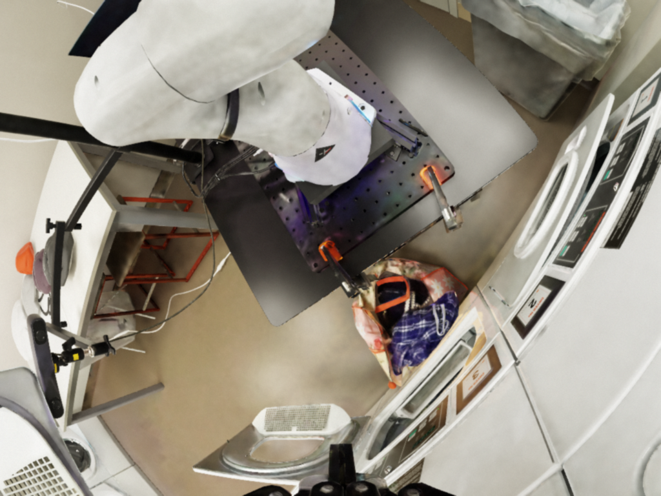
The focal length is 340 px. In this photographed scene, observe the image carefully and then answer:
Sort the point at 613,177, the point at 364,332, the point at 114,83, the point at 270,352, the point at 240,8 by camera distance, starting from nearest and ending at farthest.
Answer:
1. the point at 240,8
2. the point at 114,83
3. the point at 613,177
4. the point at 364,332
5. the point at 270,352

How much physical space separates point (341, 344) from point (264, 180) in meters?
1.276

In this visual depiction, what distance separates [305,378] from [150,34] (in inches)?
72.77

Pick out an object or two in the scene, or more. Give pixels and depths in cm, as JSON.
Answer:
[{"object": "blue plaid cloth", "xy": [415, 349], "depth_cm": 125.8}, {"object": "dryer door", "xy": [568, 191], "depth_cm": 64.1}]

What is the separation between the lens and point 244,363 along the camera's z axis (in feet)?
6.398

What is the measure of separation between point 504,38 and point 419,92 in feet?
2.770

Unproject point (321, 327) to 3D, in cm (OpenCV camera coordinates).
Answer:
(-5.0, 42.5, 176.7)

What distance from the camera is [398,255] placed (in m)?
1.622

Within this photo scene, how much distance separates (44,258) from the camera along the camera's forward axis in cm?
111.6

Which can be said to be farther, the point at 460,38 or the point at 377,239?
the point at 460,38

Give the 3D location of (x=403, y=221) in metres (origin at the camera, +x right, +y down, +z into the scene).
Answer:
(0.122, -0.044, 0.553)

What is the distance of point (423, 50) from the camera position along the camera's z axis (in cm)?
53.1

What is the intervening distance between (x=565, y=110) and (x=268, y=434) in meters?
2.057

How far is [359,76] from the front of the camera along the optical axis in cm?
56.3

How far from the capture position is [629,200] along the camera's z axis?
13.91 inches

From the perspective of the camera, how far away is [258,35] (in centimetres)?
18.2

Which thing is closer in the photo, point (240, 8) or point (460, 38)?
point (240, 8)

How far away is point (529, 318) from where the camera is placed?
51.0 centimetres
